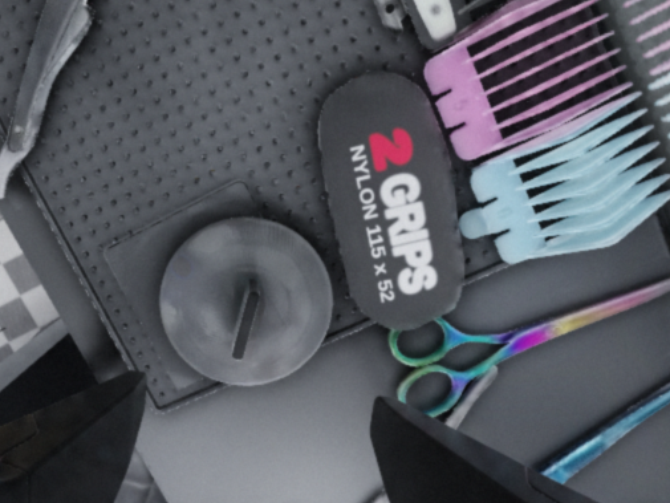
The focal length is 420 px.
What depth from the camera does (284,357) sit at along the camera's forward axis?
18.9 centimetres

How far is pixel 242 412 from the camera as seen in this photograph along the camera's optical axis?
0.214m

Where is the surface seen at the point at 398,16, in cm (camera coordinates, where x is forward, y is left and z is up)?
(19.3, -2.0, 9.9)

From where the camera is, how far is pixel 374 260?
0.203 meters

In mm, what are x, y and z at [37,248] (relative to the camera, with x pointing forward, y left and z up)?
(177, 150, 1)

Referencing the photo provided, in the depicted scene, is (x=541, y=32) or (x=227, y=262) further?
(x=541, y=32)

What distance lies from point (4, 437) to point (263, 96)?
16.9 centimetres

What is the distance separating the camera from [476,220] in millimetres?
213

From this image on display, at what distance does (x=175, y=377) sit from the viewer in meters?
0.196

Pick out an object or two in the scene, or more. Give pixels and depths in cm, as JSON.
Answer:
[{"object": "grey round scalp brush", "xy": [223, 320], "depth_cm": 17.6}, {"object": "pink clipper guard", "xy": [488, 137], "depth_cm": 20.5}]

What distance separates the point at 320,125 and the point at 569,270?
5.46 inches

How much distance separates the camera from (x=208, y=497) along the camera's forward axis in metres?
0.218

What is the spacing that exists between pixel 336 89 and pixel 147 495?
32.60 inches

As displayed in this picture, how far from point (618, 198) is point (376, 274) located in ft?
0.342

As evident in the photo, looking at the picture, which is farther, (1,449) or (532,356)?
(532,356)

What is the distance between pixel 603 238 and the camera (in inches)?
8.12

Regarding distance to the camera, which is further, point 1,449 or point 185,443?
point 185,443

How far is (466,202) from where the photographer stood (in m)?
0.217
